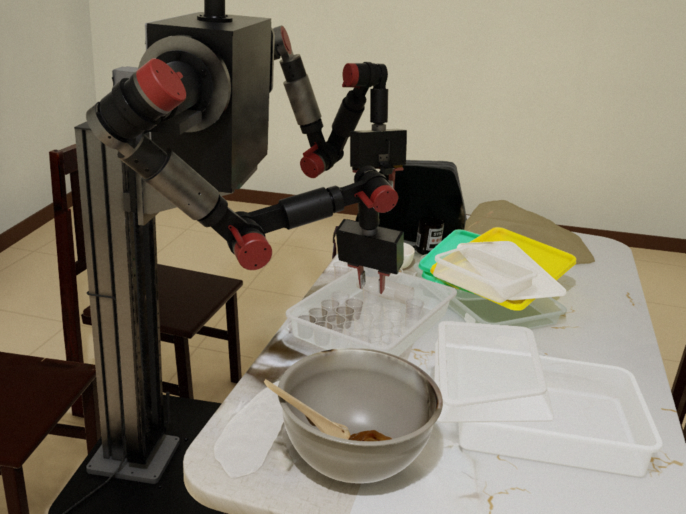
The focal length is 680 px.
From the camera, how far is the translucent box @ (492,271)? Use m.
1.58
Compute the norm of the vector from the white plastic container @ (484,357) to the white plastic bag @ (258,418). Use m.
0.45
Depth to the dark brown chair @ (190,298), please. Use m.
2.35
Tell me by how much the spot at pixel (307,164) is farther from the camera than the white plastic container @ (484,357). Use m.
0.48
which one is more distant the white plastic bag @ (258,418) or the spot at pixel (90,419)
spot at pixel (90,419)
In three-dimensional space, how far apart are the spot at pixel (301,435) and the translucent box @ (492,271)? Use m.
0.74
